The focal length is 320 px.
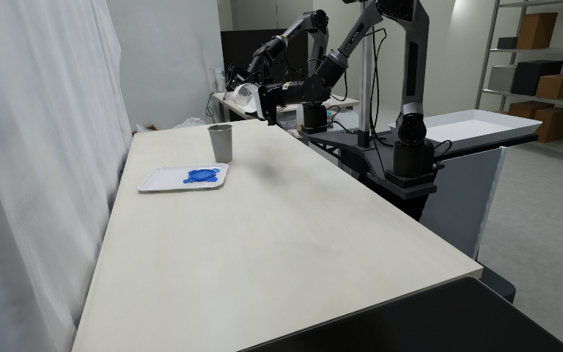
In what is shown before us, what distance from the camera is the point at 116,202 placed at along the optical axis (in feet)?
2.926

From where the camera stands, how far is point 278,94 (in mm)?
821

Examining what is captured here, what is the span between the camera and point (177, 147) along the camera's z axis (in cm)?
135.0

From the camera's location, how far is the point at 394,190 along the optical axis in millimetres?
813

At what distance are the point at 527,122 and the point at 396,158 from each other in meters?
0.778

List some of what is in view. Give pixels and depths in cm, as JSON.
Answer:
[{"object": "silver metal cup", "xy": [221, 154], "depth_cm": 112.2}, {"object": "blue lid", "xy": [206, 172], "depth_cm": 104.8}, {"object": "white tray", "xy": [173, 181], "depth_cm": 100.6}]

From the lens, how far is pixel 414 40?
684 mm

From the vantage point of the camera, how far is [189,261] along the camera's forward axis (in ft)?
2.089

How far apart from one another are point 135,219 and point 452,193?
3.182 ft

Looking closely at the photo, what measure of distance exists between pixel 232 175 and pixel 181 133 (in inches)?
25.16

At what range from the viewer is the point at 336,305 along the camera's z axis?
515mm

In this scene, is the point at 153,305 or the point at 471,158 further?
the point at 471,158

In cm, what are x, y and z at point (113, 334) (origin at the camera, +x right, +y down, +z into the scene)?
(-25.4, 24.0, 48.4)

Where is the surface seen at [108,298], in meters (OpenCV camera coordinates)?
(-0.301, 0.212, 0.554)

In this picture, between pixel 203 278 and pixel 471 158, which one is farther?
pixel 471 158

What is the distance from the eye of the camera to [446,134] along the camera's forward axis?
4.047 feet

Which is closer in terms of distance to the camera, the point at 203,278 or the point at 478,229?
the point at 203,278

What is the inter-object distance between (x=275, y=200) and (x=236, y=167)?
0.958 feet
